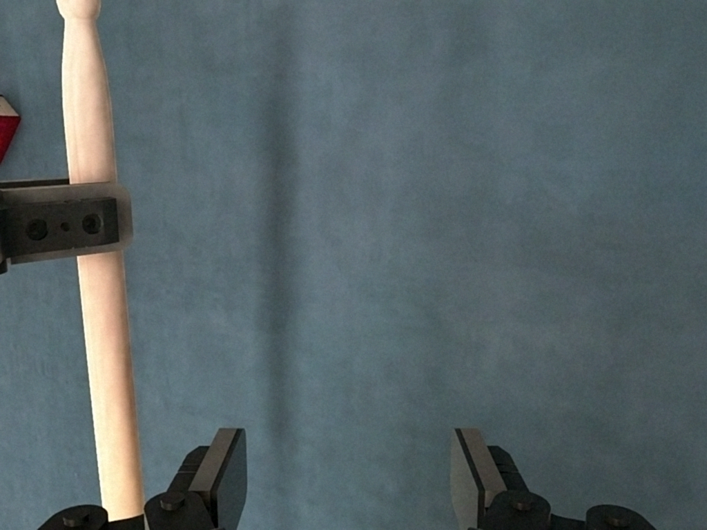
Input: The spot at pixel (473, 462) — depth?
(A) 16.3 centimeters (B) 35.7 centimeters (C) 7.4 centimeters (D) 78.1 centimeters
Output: A
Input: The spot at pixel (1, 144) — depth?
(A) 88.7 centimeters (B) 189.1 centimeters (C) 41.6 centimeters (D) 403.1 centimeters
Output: C
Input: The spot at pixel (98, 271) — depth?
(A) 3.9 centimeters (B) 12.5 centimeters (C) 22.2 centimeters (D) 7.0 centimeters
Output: C
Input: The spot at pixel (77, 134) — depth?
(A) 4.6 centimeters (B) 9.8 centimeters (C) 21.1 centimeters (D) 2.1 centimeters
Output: C
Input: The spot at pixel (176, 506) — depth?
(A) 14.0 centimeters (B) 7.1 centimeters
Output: A
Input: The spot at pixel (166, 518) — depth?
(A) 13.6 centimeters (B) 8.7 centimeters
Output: A
